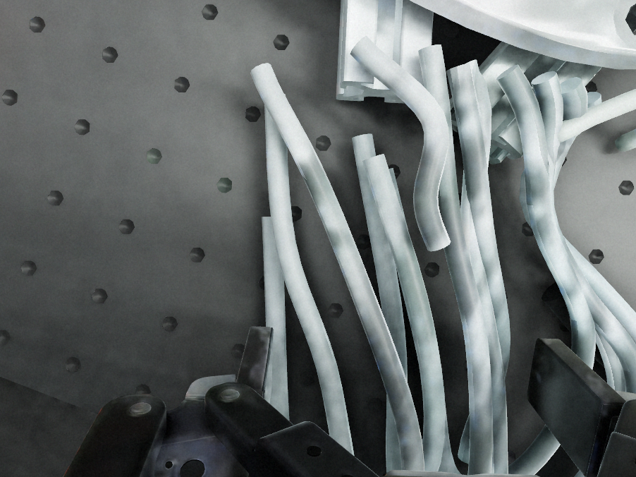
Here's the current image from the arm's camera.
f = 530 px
Input: Depth of the spot at (171, 429) from the viewer? I need it in m. Reply in plain English.
Output: Around 0.112 m.
Input: Can you tell how far the spot at (272, 34) is from the camera? I need it in m. Reply in plain English.
Output: Around 0.177 m.
Input: What distance is the pale grey cables @ (383, 204) from the camera at? I need it in m. Reply in plain English.
Output: Maybe 0.154 m.
Input: What's the depth of the spot at (35, 279) in this frame? I need it in m. Reply in plain English.
Output: Estimated at 0.177 m.
Input: does the camera sit more than 0.2 m from the spot at (390, 361)
(yes/no)
Output: No
Input: What is the depth value of the spot at (486, 200)? I need it in m. Reply in plain English.
Output: Approximately 0.151 m.
